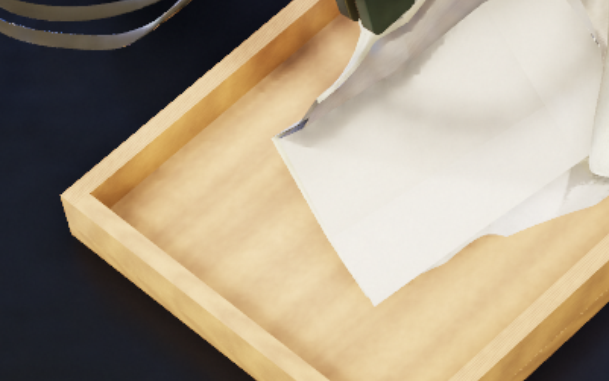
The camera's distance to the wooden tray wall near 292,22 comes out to 4.4 feet.
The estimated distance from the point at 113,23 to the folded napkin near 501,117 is 0.6 feet.
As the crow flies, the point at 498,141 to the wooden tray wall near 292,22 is 0.3 feet.
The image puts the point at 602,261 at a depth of 4.1 feet.
